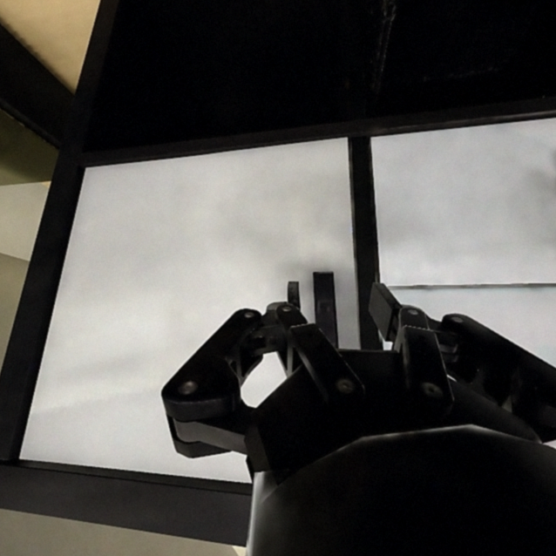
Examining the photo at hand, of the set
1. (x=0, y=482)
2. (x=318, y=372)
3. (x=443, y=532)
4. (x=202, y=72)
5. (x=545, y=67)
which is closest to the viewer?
(x=443, y=532)

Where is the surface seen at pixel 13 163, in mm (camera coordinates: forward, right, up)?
(673, -665, 286)

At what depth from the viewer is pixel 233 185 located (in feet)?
0.926

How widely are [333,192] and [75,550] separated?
0.965 metres

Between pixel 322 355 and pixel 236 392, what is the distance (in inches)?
1.21

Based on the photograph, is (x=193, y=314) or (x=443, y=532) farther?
(x=193, y=314)

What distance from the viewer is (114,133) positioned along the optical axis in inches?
15.30

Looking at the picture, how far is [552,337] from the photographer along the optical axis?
185 millimetres

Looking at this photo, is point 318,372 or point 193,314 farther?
point 193,314

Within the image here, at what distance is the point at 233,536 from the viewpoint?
18.6 centimetres

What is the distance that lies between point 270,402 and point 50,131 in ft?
2.693

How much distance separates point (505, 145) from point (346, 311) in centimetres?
22.3

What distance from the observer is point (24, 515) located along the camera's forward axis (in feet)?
1.816

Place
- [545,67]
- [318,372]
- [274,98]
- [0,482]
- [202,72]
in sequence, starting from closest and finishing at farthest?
[318,372] < [0,482] < [545,67] < [202,72] < [274,98]

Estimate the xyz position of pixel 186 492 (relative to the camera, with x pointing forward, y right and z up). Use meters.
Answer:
(0.201, -0.075, -0.181)

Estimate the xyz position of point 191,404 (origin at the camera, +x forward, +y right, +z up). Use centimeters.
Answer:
(7.3, -2.5, -3.8)

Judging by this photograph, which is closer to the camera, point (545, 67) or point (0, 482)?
point (0, 482)

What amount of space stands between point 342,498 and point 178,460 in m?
0.241

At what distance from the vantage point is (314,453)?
0.059 m

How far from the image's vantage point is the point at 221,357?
0.296 ft

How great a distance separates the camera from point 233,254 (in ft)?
0.848

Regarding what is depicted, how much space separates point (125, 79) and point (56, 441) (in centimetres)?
50.0

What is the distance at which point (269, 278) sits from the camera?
243mm
